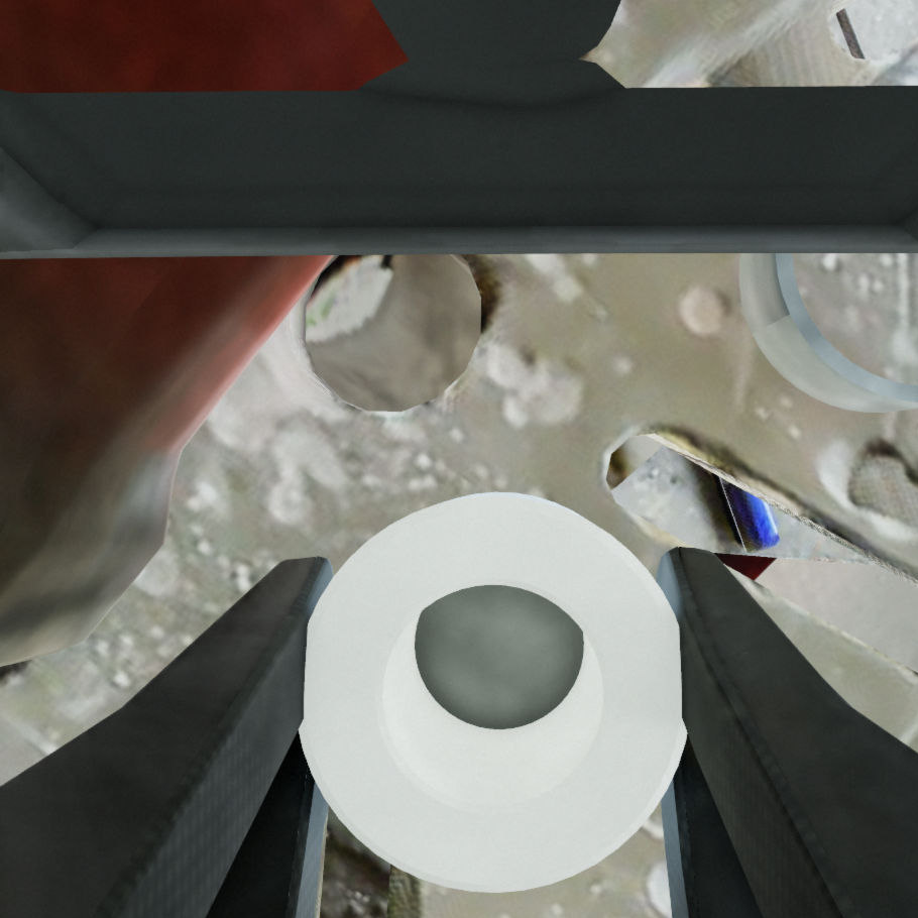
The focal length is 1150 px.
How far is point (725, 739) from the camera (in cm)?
8.2
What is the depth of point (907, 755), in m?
0.07
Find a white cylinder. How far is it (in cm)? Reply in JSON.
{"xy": [455, 760], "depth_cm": 11.3}
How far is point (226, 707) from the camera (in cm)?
8.1
